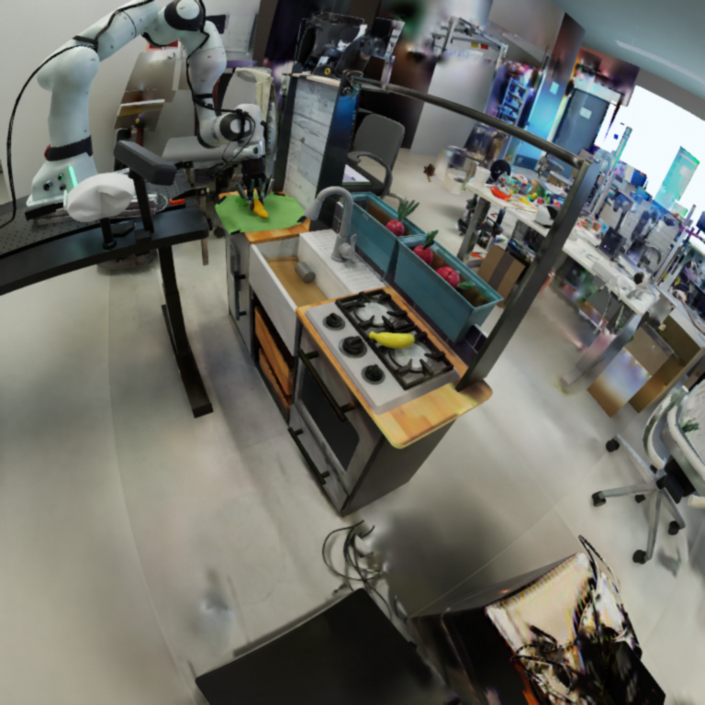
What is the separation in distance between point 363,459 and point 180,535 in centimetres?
64.2

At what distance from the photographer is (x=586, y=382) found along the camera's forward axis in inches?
67.95

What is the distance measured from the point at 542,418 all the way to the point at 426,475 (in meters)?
0.696

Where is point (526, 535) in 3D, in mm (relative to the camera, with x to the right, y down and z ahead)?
(632, 666, 1077)

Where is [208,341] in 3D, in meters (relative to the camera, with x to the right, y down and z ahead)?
(-0.614, -0.049, 1.447)

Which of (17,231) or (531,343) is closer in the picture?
(17,231)

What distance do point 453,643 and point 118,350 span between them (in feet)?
5.165

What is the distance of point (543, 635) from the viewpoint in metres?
0.456

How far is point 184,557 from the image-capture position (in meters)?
0.853

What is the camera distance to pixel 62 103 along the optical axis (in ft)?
1.576

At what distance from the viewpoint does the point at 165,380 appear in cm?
126.6

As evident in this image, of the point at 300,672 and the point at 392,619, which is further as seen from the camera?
the point at 392,619

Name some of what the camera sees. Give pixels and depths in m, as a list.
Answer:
- work chair (679, 475): 0.931 m

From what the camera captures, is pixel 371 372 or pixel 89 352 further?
pixel 89 352

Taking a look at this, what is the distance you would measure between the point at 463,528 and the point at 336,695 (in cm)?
69.8

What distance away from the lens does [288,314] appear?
86.7 centimetres

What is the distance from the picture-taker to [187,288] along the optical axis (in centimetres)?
165.3

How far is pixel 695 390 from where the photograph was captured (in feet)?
2.757
